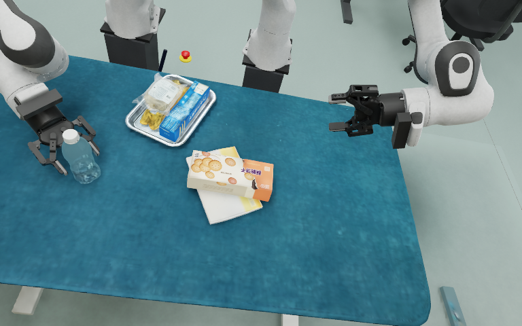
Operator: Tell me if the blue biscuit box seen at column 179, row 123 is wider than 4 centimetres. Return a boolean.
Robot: True
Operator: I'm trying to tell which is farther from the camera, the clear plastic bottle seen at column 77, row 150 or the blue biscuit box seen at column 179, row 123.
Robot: The blue biscuit box.
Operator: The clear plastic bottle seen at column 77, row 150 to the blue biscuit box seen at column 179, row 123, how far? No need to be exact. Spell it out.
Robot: Twenty-eight centimetres.
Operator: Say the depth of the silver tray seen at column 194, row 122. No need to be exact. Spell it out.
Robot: One hundred five centimetres.
